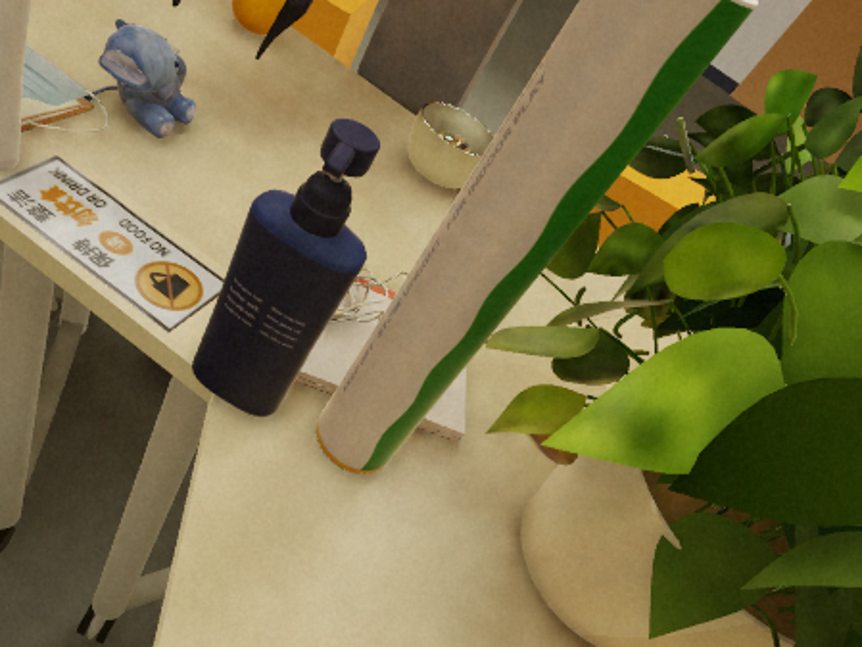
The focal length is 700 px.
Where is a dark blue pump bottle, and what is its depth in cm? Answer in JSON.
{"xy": [302, 250], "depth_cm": 42.4}
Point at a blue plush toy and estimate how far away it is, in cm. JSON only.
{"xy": [160, 66], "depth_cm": 66.5}
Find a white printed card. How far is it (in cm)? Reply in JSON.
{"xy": [106, 231], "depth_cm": 60.0}
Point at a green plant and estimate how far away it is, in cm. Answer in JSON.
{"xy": [697, 527], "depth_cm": 38.9}
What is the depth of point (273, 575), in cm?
46.3
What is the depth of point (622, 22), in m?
0.302
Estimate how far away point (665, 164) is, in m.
0.430
